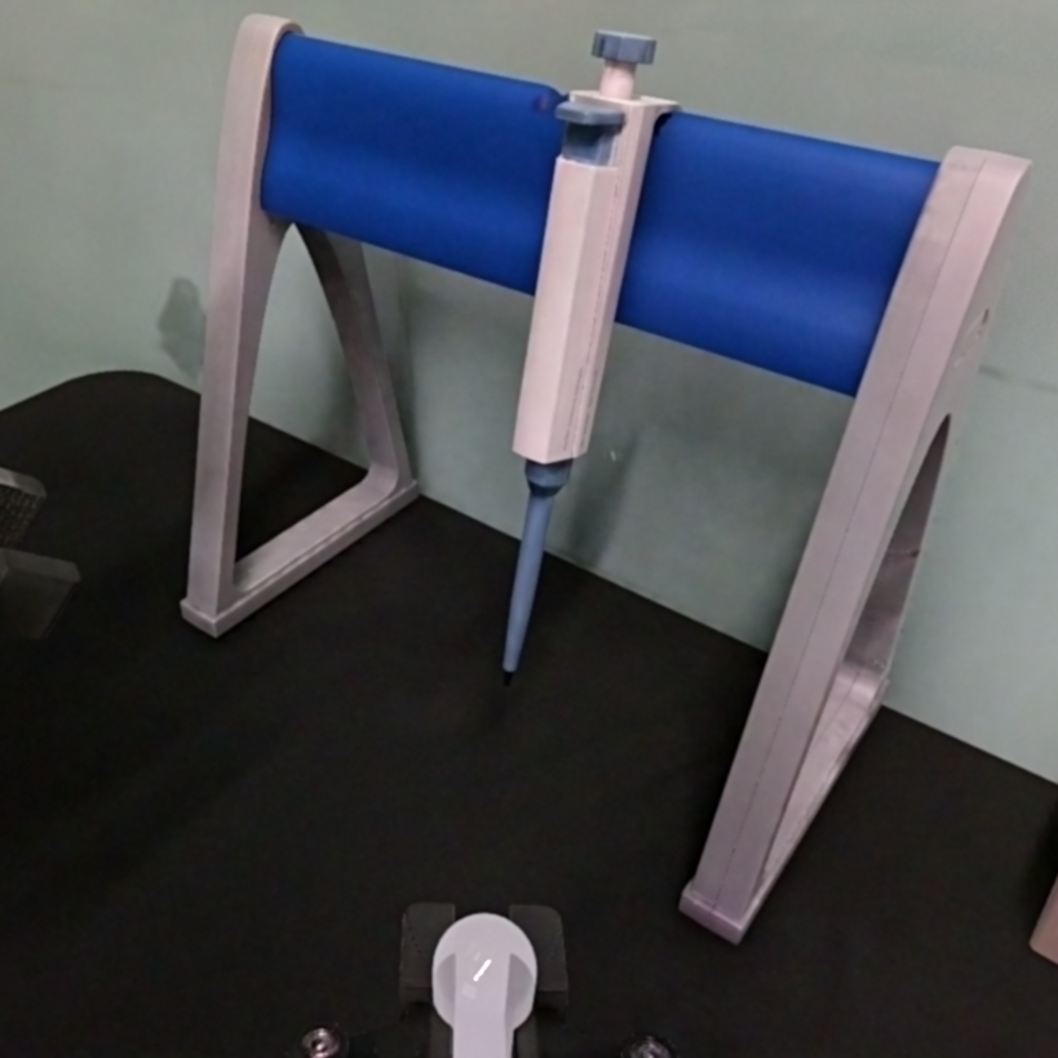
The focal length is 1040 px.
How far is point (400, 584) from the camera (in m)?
0.57
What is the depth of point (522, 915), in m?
0.16
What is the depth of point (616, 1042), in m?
0.36
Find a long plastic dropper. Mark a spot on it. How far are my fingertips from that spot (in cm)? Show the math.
Where the fingertips would meet: pixel (480, 947), depth ~ 16.8 cm
Long plastic dropper: pixel (496, 951), depth ~ 14.1 cm
Ahead = object depth - fingertip depth = 14.1 - 16.8 = -2.7 cm
Right of the fingertips ~ 0.1 cm
Down from the fingertips ~ -1.0 cm
Total distance = sqrt(ahead**2 + right**2 + down**2) = sqrt((-2.7)**2 + 0.1**2 + (-1.0)**2) = 2.9 cm
